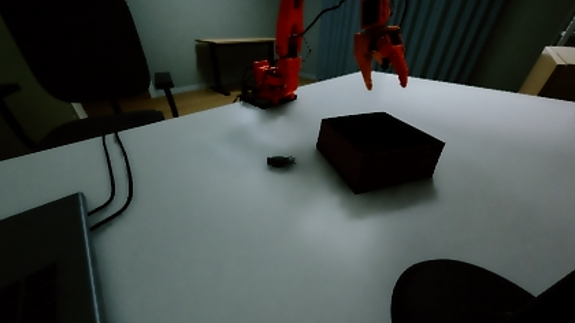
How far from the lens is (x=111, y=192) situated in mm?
245

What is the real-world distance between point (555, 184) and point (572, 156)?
0.125 metres

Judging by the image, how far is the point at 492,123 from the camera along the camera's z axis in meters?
0.430

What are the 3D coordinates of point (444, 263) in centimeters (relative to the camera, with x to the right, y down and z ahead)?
(12.6, 8.1, 16.6)

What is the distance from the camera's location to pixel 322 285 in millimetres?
165

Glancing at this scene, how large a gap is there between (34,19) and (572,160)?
1.753 metres

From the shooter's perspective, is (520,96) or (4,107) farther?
(4,107)

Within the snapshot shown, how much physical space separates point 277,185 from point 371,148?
17.9 centimetres

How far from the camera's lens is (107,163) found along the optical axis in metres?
0.298

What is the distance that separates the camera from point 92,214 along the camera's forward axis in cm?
22.2

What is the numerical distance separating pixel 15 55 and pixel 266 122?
1698 mm

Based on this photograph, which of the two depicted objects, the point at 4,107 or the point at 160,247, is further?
the point at 4,107

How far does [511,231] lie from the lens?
0.207 meters

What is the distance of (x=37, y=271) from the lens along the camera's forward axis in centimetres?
15.8

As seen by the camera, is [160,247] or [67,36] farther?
[67,36]

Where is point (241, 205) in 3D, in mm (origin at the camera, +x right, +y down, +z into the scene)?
(-51, 49, 233)

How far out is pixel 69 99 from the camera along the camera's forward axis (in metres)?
1.004
